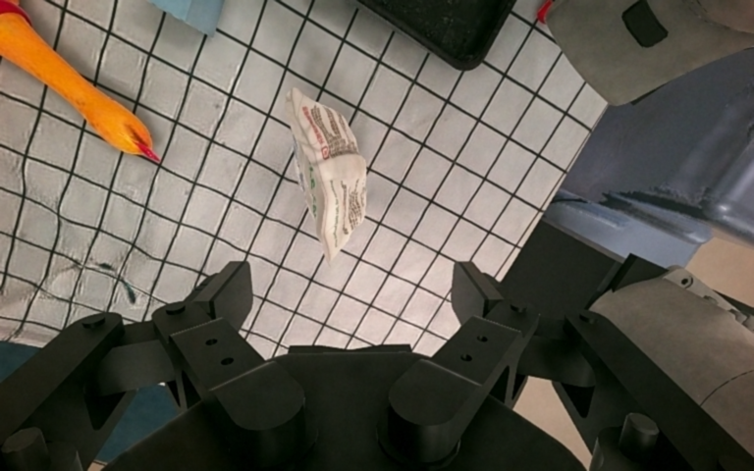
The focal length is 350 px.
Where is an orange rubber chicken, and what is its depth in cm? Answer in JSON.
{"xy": [27, 43], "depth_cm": 28.8}
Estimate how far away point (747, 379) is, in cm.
28.8
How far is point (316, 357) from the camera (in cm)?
8.3
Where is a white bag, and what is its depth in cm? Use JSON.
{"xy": [321, 149], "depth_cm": 22.5}
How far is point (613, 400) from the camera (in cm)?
7.8
